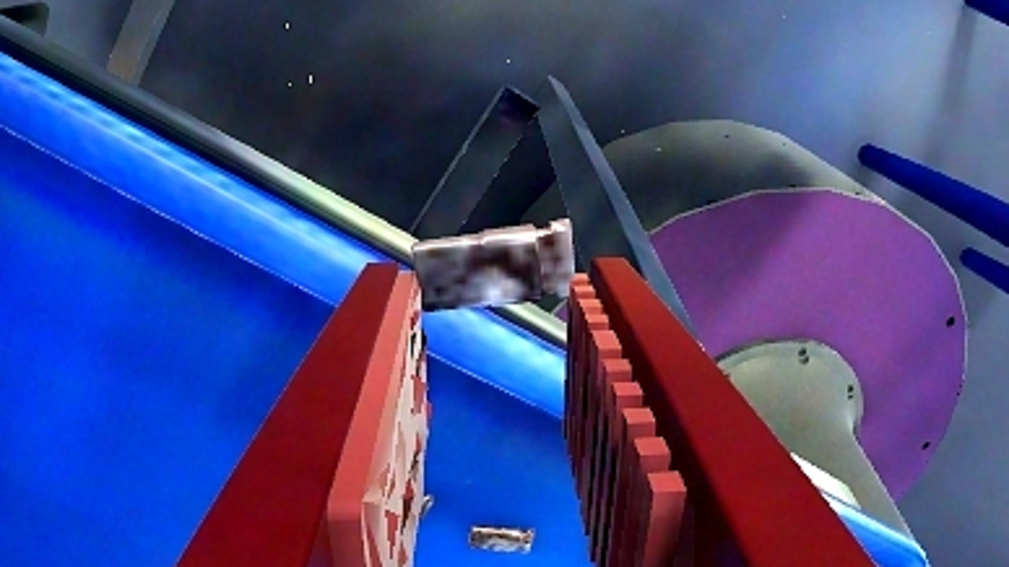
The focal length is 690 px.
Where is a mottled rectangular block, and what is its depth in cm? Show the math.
Pixel: (503, 271)
Edge pixels: (416, 278), (574, 257)
Span in pixels = sqrt((574 - 416)^2 + (278 - 257)^2) = 159 px
Real span: about 1.7 cm
Distance = focal length * real span / span in pixels = 690 * 1.7 / 159 = 7.4 cm
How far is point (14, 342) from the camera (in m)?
0.155
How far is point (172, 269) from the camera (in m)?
0.145
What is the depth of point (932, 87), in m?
0.796
